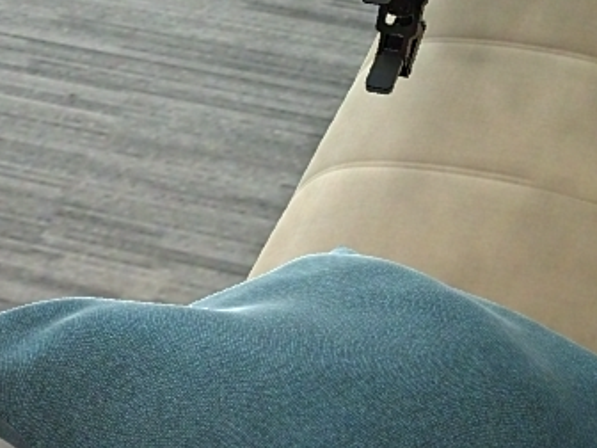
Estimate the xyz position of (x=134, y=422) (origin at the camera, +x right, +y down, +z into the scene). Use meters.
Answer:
(-0.097, 0.117, 1.216)

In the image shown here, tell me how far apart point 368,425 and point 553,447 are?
0.420ft

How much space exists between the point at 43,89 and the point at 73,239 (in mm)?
293

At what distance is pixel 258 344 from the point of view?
1241mm

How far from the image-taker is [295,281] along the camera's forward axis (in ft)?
4.490

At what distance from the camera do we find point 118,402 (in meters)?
1.230

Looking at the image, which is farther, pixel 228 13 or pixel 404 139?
pixel 228 13

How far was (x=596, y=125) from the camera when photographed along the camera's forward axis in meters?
1.865

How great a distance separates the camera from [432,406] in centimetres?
120.6

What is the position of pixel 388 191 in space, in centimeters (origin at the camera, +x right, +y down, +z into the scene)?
(7.9, -2.9, 181.1)

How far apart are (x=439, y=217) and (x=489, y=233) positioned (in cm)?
4.7

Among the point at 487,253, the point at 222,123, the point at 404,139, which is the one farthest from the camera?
the point at 222,123

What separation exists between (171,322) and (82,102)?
52.32 inches

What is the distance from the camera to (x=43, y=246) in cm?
236.7

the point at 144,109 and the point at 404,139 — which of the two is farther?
the point at 144,109

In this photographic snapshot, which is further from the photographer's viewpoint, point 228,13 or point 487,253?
point 228,13

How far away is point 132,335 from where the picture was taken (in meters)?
1.259

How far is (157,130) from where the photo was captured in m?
2.525

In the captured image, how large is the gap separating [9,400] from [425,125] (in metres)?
0.698

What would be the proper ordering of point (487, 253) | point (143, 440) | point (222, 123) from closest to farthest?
point (143, 440), point (487, 253), point (222, 123)

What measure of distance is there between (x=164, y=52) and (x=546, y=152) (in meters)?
0.915

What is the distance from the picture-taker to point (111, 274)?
2.328m

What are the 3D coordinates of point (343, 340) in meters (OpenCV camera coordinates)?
(0.027, 0.070, 1.249)
